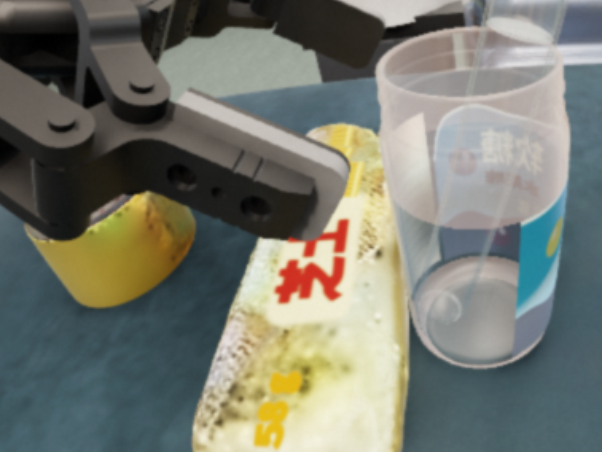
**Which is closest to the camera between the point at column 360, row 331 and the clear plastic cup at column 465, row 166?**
clear plastic cup at column 465, row 166

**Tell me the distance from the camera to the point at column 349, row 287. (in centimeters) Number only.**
15.5

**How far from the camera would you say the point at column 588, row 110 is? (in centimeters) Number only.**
27.7

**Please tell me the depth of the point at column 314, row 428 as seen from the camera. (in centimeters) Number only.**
12.3

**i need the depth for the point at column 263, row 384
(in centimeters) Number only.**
13.5

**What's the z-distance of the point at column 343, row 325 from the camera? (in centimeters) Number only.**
14.4

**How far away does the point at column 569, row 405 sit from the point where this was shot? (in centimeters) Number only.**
14.7

